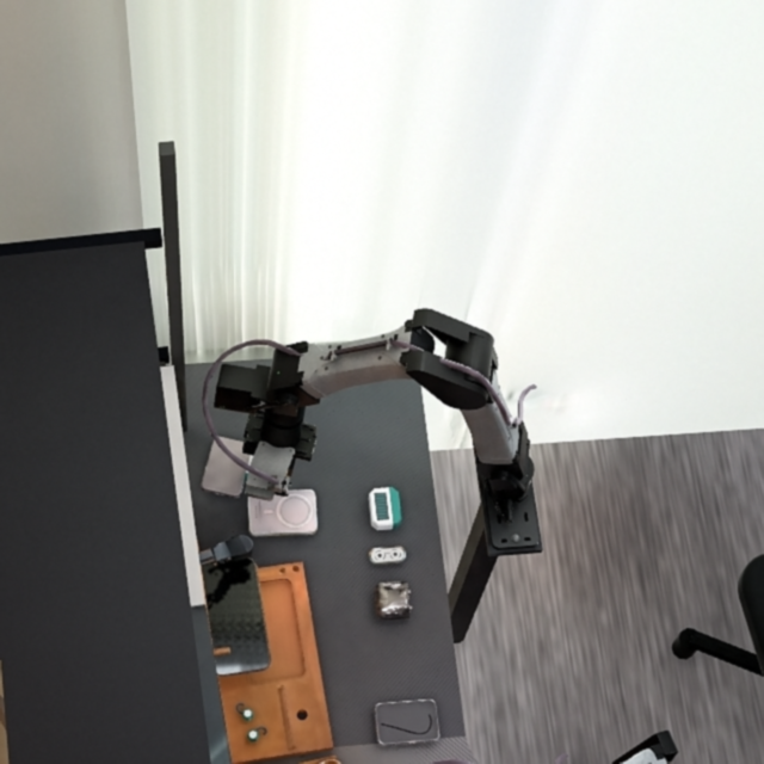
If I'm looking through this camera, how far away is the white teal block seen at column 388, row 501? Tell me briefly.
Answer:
Estimated at 2.58 m.
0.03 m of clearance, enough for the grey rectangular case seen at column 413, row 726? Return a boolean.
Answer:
false
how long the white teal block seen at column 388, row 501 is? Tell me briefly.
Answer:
About 0.06 m.
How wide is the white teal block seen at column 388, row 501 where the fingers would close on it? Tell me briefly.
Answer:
0.04 m, roughly.
